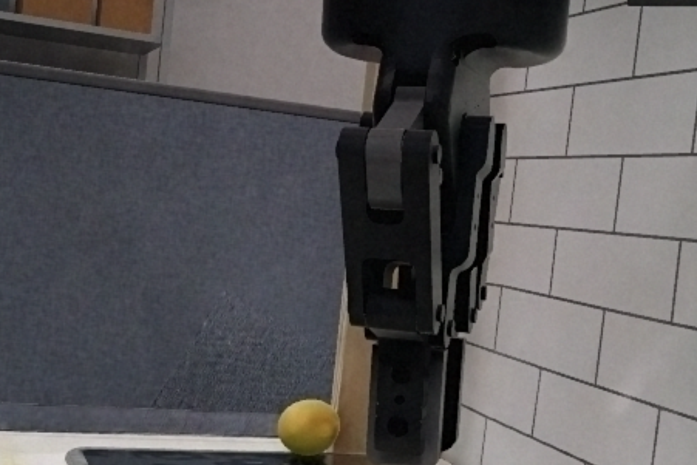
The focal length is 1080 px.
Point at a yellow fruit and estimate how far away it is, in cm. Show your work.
Pixel: (312, 436)
Opposite edges: (278, 427), (340, 427)
Apparent size = 340 - 278 = 62 px
Actual size ~ 3.5 cm
Distance = focal length * actual size / apparent size = 1080 * 3.5 / 62 = 61.0 cm
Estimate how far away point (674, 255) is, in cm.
48.1
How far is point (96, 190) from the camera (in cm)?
77.8
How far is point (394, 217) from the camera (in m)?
0.288
